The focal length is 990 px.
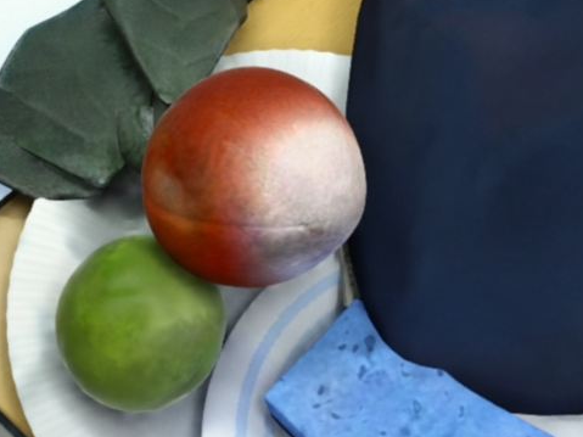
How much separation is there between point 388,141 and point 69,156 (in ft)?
0.435

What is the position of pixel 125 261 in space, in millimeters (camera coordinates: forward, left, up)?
(357, 59, -15)

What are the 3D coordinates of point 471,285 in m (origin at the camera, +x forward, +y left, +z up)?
(0.358, -0.065, -0.024)

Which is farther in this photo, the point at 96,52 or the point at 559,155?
the point at 96,52

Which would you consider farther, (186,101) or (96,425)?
(96,425)

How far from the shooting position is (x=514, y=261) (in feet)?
1.161

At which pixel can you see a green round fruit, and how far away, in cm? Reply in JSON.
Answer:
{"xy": [138, 308], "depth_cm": 34.6}

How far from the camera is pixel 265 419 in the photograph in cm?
38.5

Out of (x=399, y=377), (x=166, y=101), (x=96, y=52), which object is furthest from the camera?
(x=96, y=52)

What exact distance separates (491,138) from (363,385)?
10.3 centimetres

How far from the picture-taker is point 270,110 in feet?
1.091

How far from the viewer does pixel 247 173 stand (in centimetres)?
32.5

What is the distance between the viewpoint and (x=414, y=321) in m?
0.368

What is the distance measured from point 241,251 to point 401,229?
70 mm

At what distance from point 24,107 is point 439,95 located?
0.176 m

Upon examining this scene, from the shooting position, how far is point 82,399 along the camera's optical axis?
386 mm

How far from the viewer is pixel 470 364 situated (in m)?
0.366

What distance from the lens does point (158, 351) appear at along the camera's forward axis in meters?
0.347
